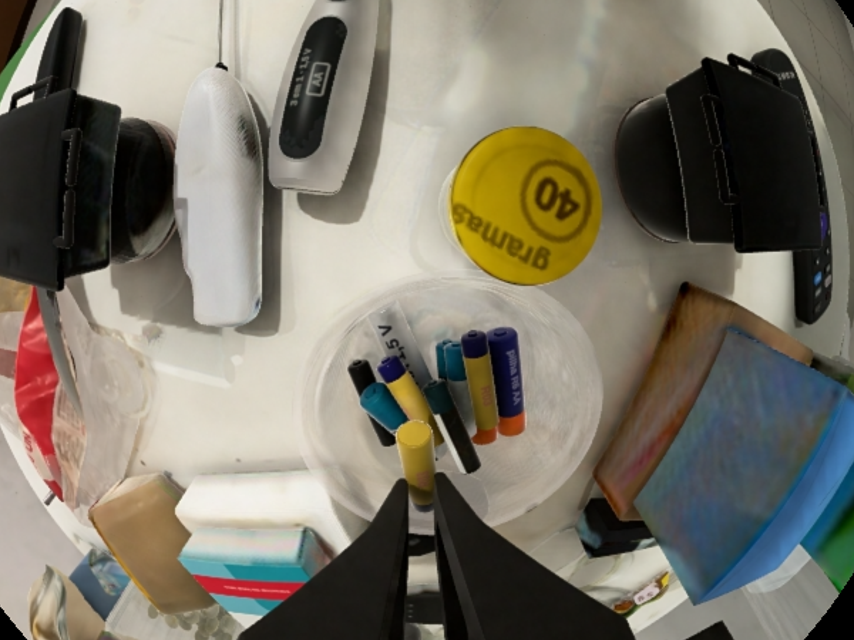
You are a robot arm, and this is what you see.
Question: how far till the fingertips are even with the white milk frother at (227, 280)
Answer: 2.9 cm

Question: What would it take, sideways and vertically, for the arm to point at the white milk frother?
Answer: Left by 6.8 cm, then up by 6.1 cm

